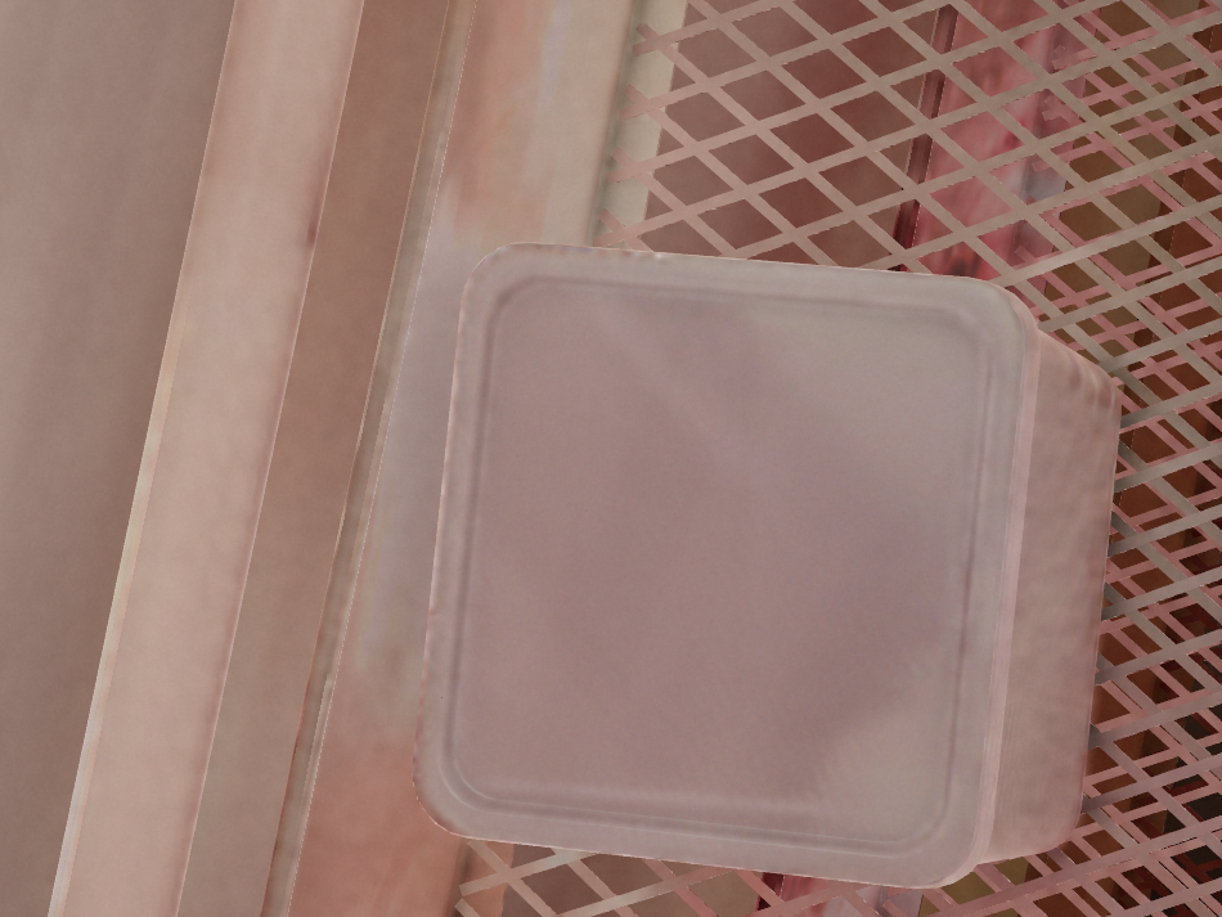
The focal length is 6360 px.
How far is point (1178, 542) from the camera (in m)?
1.669
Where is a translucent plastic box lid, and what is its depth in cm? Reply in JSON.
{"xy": [660, 435], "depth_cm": 104.9}
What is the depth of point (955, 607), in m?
1.031
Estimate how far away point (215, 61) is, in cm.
109.2
